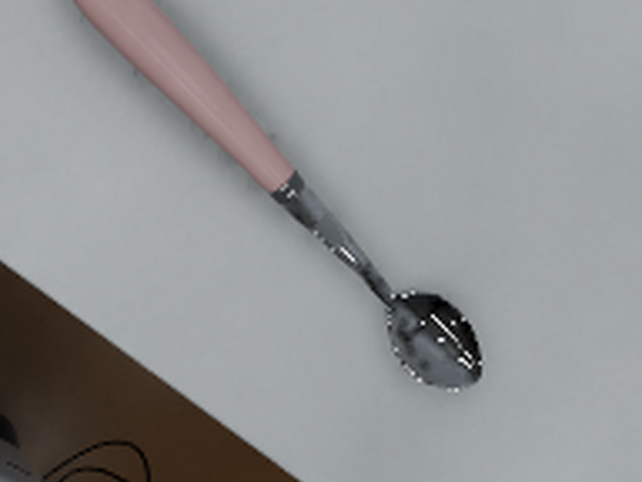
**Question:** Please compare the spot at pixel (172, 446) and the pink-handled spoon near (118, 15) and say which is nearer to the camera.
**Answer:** the pink-handled spoon near (118, 15)

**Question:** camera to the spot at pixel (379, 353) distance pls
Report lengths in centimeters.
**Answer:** approx. 17.3cm

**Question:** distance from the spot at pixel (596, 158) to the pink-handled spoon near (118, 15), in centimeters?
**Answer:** approx. 18.3cm

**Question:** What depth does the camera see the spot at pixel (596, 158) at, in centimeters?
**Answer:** approx. 21.5cm

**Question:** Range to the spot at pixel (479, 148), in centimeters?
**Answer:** approx. 18.2cm

